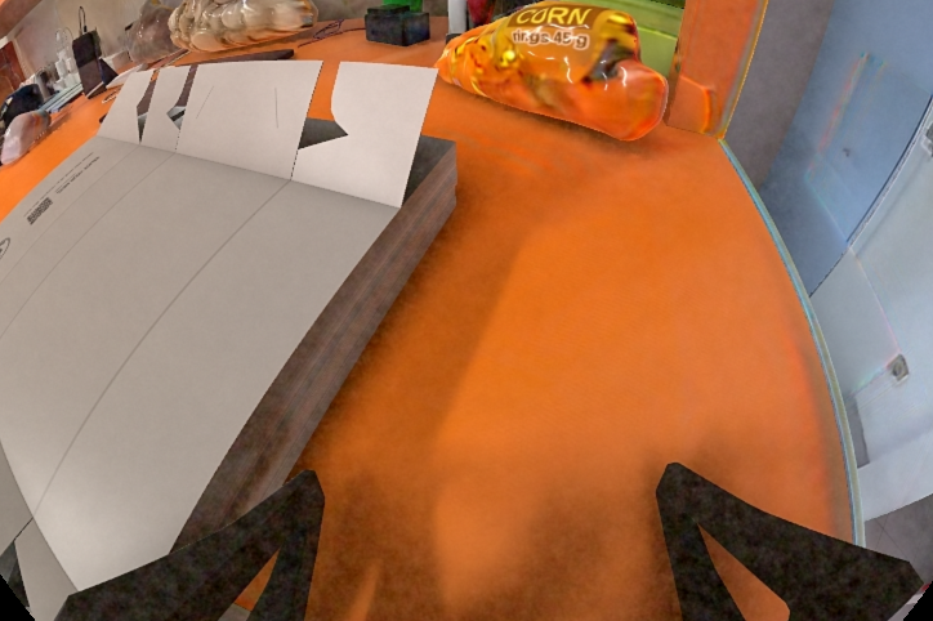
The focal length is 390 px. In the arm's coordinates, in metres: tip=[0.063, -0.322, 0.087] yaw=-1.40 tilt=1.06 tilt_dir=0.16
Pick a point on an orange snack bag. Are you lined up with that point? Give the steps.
Orange snack bag: at (607, 71)
Going straight down, the gripper lands at: (490, 502)
Gap right in the picture ≈ 0.076 m
Gap up in the picture ≈ 0.207 m
Picture right, in the arm's axes = (cos(yaw), sin(yaw)) = (cos(-1.40), sin(-1.40)) = (0.170, -0.985)
Picture up, in the arm's axes = (-sin(yaw), cos(yaw)) = (0.985, 0.170)
Move = gap right × picture right + gap up × picture up = 0.076 × (0.170, -0.985) + 0.207 × (0.985, 0.170) = (0.217, -0.040) m
Goal = tip + move = (0.063, -0.322) + (0.217, -0.040) = (0.280, -0.362) m
Length of the move = √(0.217² + (-0.040)²) = 0.221 m
Lined up (within 0.02 m)? 0.221 ≥ 0.02, so no
